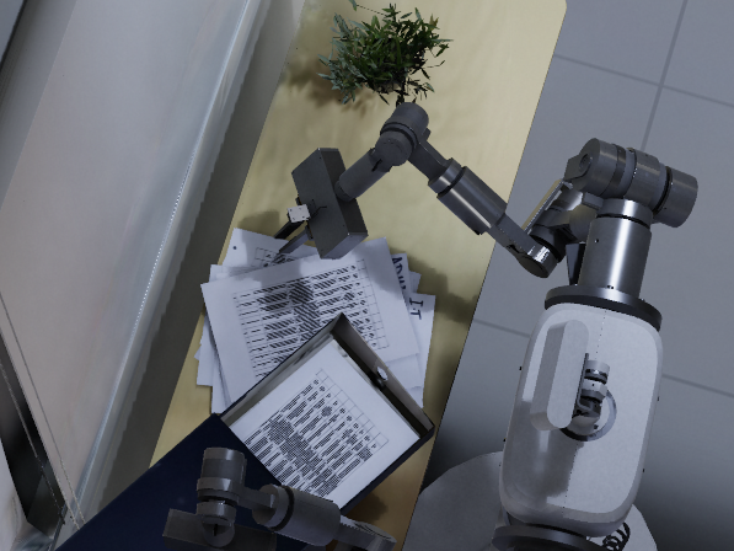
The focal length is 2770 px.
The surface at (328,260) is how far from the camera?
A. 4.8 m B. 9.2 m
A. 4.8 m

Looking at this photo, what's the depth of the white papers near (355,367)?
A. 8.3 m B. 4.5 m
B. 4.5 m

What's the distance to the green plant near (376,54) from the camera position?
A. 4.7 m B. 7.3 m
A. 4.7 m

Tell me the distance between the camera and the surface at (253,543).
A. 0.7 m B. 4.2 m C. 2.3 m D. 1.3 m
B. 4.2 m

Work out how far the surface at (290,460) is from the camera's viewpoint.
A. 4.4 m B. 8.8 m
A. 4.4 m

